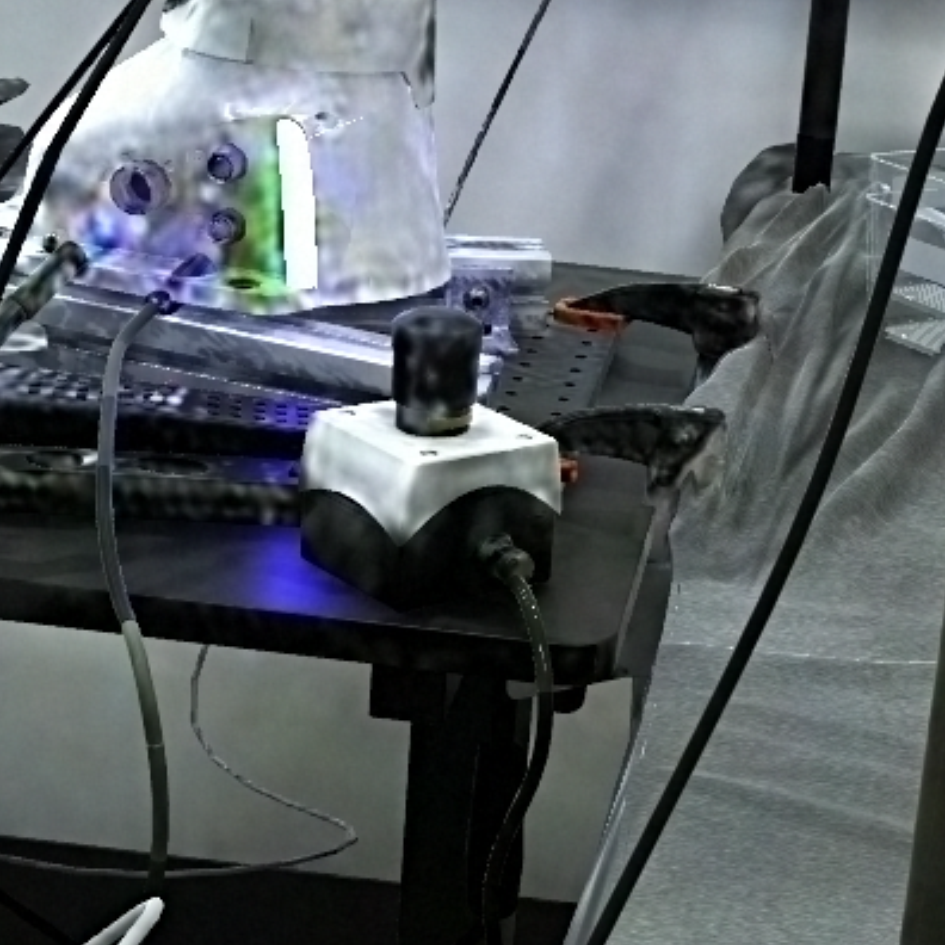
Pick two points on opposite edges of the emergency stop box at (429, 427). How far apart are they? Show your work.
True size ≈ 11.9 cm
Edges: (429, 305), (429, 605)
Apparent size = 605 − 305 = 300 px
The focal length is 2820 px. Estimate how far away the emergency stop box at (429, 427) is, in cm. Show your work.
Distance = focal length × true size ÷ apparent size = 2820 × 11.9 ÷ 300 = 111.9 cm
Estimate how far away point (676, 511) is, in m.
1.27
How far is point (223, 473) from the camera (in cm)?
119.4
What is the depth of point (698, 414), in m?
1.26
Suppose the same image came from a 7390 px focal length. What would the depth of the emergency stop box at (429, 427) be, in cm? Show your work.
Distance = focal length × true size ÷ apparent size = 7390 × 11.9 ÷ 300 = 293.1 cm
